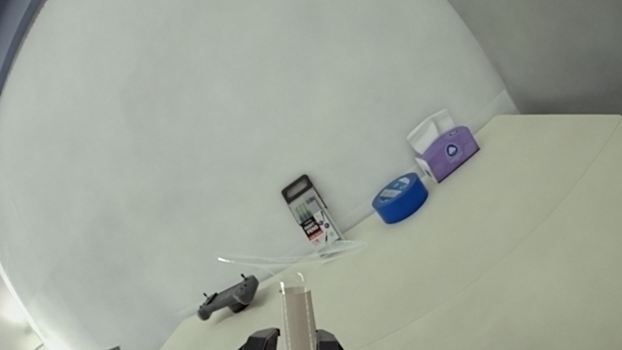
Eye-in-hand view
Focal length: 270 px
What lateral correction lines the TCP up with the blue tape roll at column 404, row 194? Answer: 18.0 centimetres right or so.
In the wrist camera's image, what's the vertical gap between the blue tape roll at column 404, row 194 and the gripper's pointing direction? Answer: Target offset 3.0 centimetres up.
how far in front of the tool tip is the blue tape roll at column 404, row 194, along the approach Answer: It's 39.3 centimetres.
